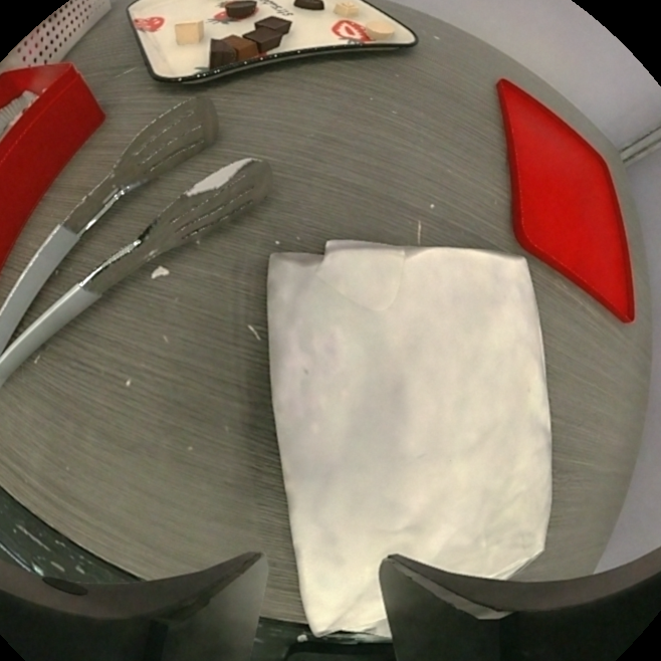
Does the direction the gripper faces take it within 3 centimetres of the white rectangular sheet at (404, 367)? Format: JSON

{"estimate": false}

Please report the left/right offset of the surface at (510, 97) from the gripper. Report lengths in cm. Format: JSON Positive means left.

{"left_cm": -21.6}

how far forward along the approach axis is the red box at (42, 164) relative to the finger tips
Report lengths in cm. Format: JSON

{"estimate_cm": 7.8}

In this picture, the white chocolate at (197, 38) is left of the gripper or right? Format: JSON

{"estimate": "left"}

